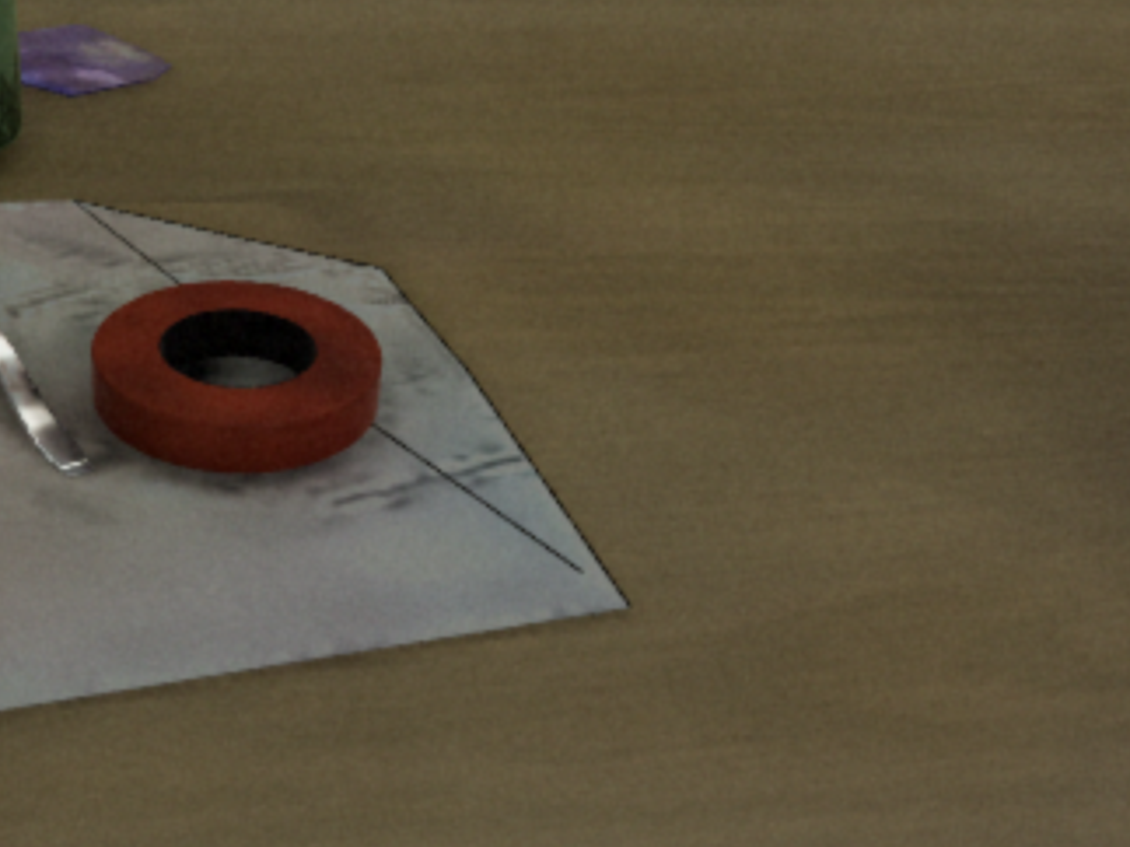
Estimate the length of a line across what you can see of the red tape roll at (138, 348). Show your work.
True span ≈ 8.9 cm
Edges: (91, 376), (380, 376)
Apparent span = 380 - 91 = 289 px
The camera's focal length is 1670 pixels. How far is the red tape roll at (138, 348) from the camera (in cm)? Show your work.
Depth = focal length * true span / apparent span = 1670 * 8.9 / 289 = 51.4 cm
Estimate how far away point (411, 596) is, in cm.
46.3
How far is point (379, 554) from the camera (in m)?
0.477
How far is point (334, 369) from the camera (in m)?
0.524
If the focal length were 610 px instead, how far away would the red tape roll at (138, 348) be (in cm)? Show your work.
Depth = focal length * true span / apparent span = 610 * 8.9 / 289 = 18.8 cm
